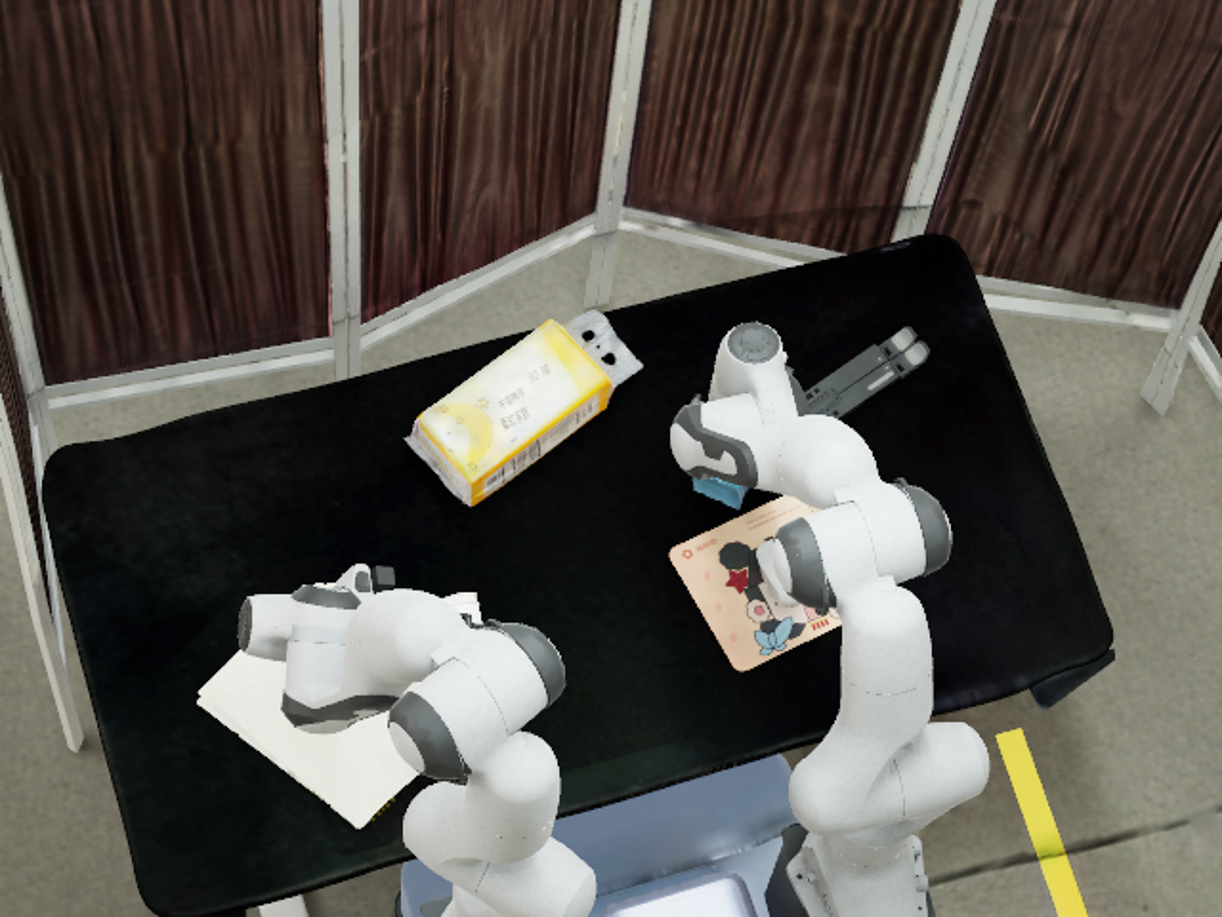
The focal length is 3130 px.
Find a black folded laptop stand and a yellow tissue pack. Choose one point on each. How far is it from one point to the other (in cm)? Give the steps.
Black folded laptop stand: pixel (858, 388), depth ≈ 451.9 cm
Yellow tissue pack: pixel (512, 426), depth ≈ 438.3 cm
Gap in the image plane ≈ 49.9 cm
Depth gap = 451.9 − 438.3 = 13.6 cm
Straight-line distance = √(gap in the image plane² + depth gap²) = √(49.9² + 13.6²) = 51.7 cm
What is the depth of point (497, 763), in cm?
357.7
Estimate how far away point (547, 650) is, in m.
3.585
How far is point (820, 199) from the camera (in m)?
4.983
